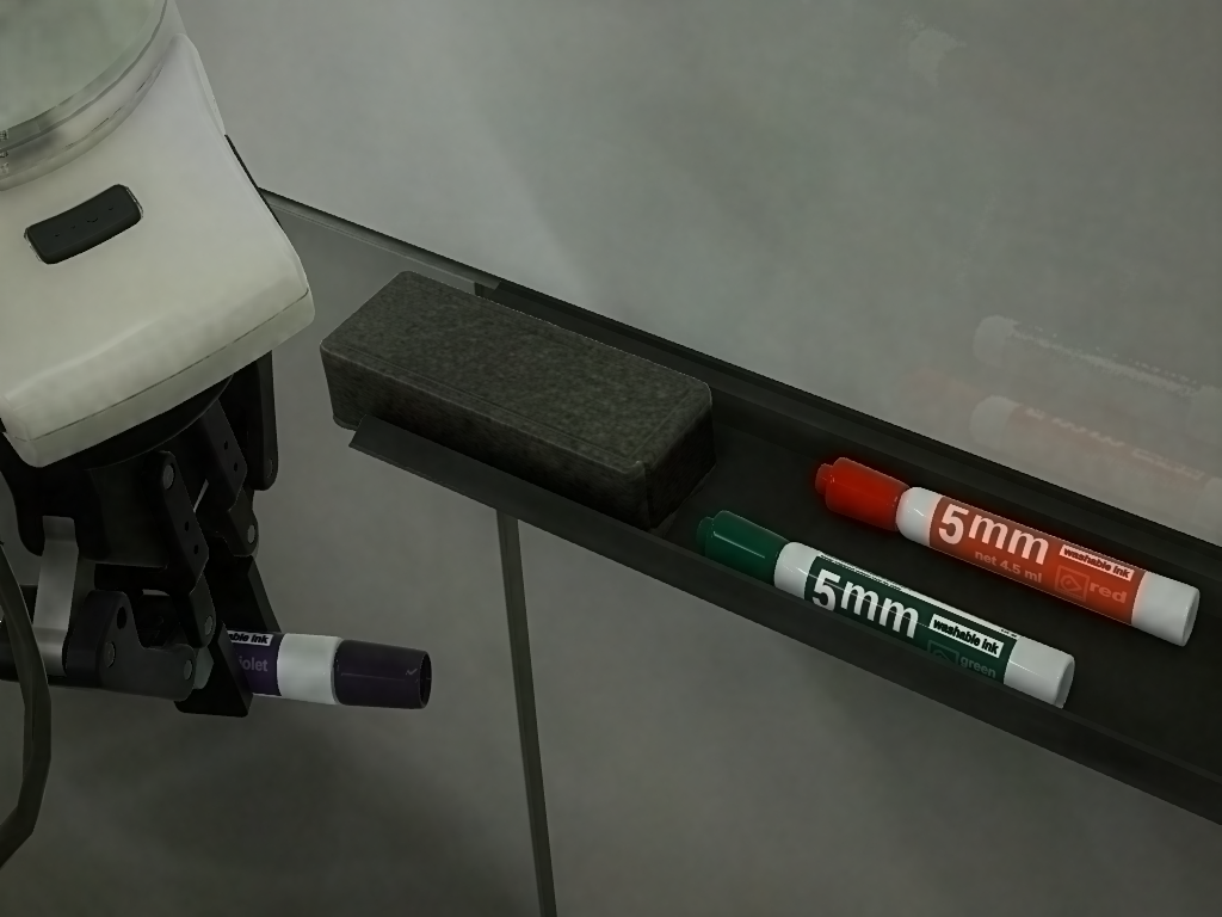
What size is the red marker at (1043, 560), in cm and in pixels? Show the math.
Actual span ≈ 9.4 cm
Endpoints: (898, 503), (1194, 619)
Span in the image = √((1194 − 898)² + (619 − 503)²) = 318 px
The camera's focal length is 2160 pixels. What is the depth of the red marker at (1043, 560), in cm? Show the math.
Depth = focal length × actual span ÷ span in the image = 2160 × 9.4 ÷ 318 = 63.8 cm
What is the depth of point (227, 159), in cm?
42.1
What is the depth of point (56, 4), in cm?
40.3
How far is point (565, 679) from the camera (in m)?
0.873
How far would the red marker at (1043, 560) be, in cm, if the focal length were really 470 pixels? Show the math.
Depth = focal length × actual span ÷ span in the image = 470 × 9.4 ÷ 318 = 13.9 cm
